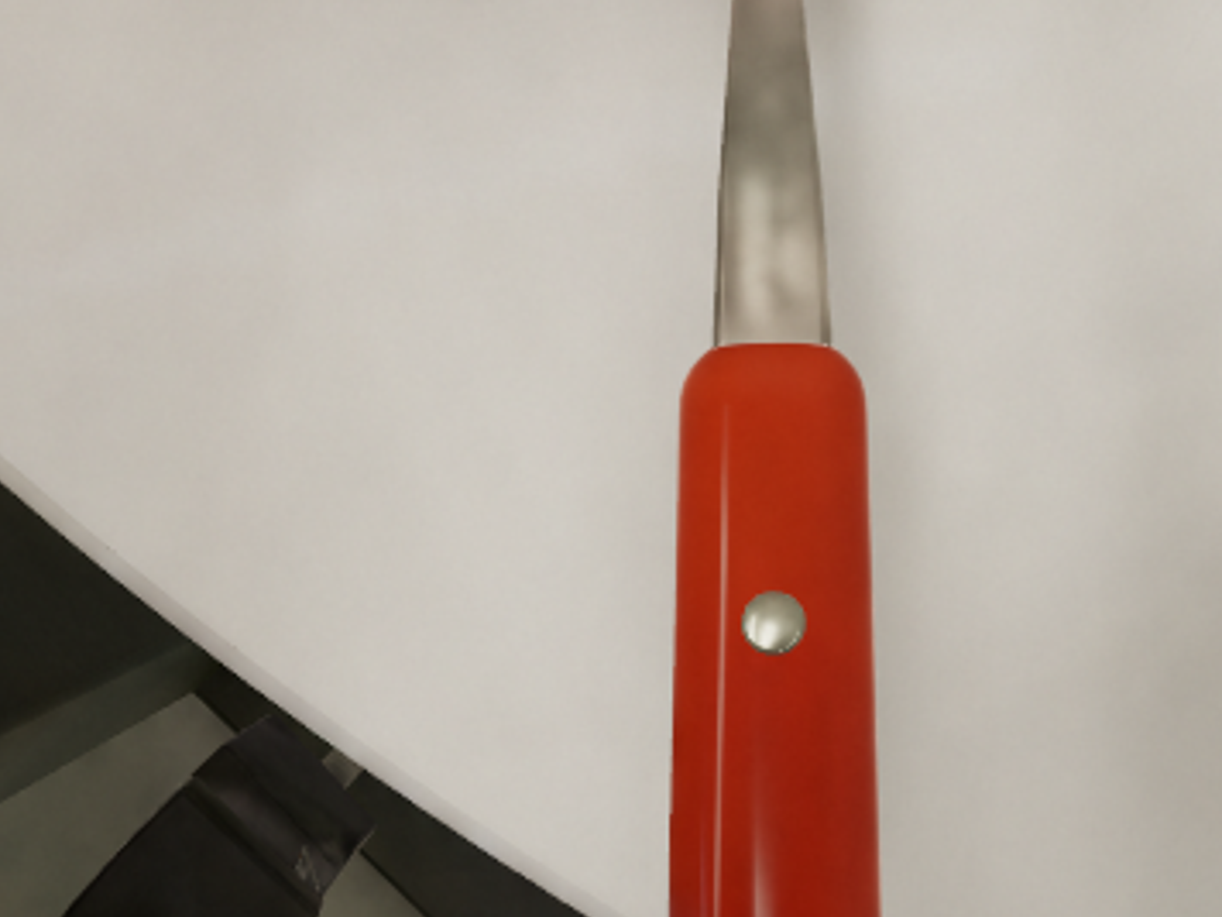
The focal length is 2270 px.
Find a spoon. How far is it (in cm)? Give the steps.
Location: (794, 551)
Opposite edges: (673, 611), (874, 611)
Size in the image = 874 - 673 = 201 px
True size: about 1.5 cm
Distance from the camera = focal length * true size / size in the image = 2270 * 1.5 / 201 = 16.9 cm
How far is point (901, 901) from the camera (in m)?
0.235
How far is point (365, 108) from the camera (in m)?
0.227
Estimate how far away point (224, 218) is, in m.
0.228
